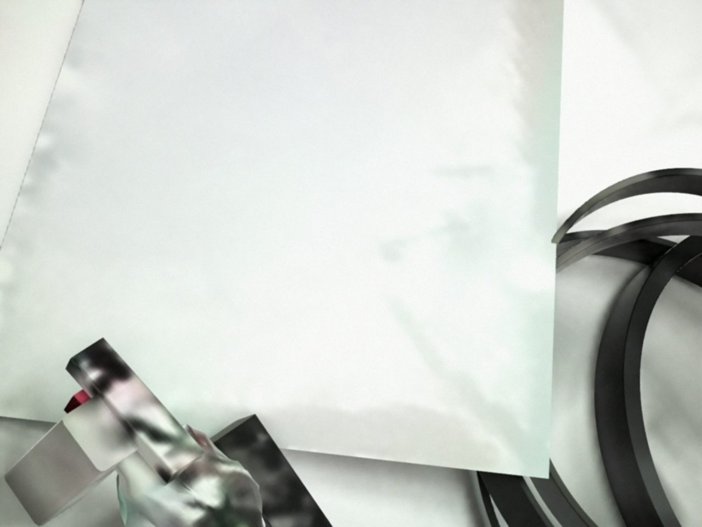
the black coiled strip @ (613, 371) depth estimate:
102.7 centimeters
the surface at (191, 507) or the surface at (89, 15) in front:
The surface at (191, 507)
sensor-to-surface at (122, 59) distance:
99.0 centimeters
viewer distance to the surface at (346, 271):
97.2 centimeters
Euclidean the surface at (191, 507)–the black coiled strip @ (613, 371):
24.6 centimeters
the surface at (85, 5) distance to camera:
99.6 centimeters
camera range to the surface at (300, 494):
90.0 centimeters
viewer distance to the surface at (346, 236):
97.9 centimeters
